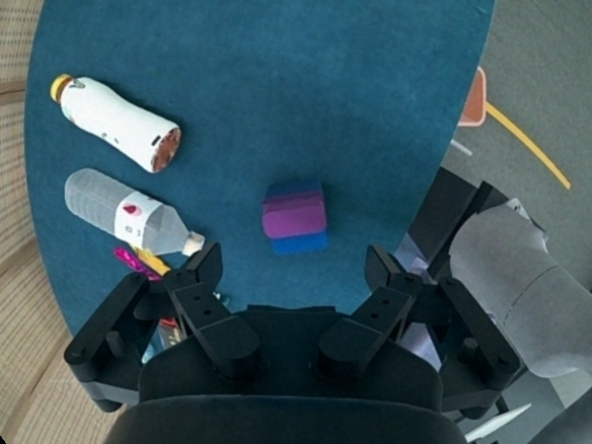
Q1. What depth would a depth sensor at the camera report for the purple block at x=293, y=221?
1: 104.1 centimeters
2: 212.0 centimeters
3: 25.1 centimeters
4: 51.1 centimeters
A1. 3

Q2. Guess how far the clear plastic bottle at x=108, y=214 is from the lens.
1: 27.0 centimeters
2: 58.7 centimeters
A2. 1

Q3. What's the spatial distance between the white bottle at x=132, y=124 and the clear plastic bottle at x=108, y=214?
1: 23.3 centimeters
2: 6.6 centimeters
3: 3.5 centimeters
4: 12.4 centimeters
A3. 4

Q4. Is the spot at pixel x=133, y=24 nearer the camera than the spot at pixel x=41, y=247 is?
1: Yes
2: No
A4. 1

